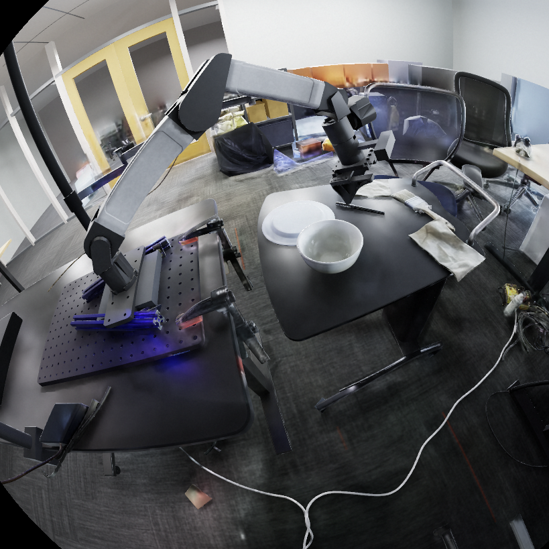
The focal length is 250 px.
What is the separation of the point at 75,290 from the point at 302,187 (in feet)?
6.335

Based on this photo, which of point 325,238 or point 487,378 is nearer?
point 325,238

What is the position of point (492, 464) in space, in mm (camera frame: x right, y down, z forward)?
(849, 793, 540)

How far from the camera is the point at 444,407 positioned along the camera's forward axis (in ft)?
2.590

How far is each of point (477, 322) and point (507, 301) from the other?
26.6cm

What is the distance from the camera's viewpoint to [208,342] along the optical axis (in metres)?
0.370

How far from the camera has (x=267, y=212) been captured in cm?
70.7

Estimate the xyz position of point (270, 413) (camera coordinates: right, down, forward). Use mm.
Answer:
(-26, 542, 888)

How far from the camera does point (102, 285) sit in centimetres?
48.6

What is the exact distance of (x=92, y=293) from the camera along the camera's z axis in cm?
48.1

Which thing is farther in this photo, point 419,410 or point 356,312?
point 419,410

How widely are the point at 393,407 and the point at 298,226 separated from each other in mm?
828

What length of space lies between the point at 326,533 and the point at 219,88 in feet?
4.236

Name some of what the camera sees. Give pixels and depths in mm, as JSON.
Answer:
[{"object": "wrinkled paper", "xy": [465, 262], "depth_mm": 417}, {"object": "paint brush", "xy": [413, 205], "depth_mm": 585}, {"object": "white bowl", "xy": [320, 247], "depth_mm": 547}]

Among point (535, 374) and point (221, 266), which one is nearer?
point (221, 266)

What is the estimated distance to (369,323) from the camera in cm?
115.2

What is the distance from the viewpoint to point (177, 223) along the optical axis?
62.5 centimetres

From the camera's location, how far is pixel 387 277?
473 mm
